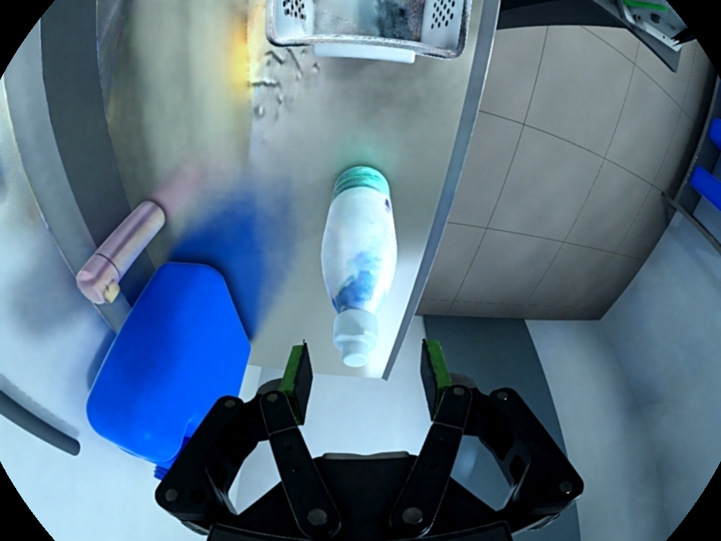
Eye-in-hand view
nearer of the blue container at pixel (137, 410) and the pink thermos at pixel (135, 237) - The blue container
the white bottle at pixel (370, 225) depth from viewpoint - 10.1 in
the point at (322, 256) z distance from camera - 10.3 in
